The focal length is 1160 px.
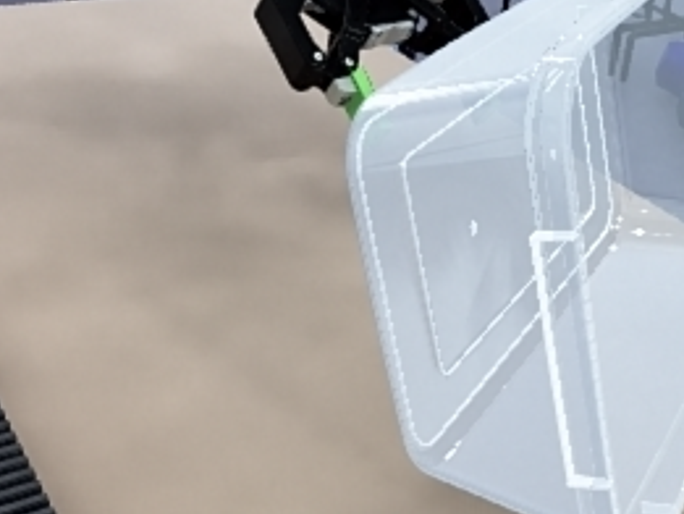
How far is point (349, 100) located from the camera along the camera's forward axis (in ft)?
2.20

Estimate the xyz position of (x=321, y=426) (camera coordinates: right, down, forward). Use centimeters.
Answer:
(-0.8, 7.4, 52.0)

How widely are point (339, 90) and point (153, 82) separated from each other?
250mm

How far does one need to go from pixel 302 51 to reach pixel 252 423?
230mm

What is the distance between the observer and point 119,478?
48.9 cm

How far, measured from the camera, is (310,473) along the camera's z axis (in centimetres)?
49.2

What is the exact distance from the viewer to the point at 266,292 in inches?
24.32

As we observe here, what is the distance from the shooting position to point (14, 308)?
599 millimetres

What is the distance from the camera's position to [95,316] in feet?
1.95

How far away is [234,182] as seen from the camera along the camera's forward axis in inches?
28.78

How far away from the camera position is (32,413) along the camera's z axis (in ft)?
1.73

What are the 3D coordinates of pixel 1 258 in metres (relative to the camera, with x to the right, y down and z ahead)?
(-0.173, 0.000, 0.641)
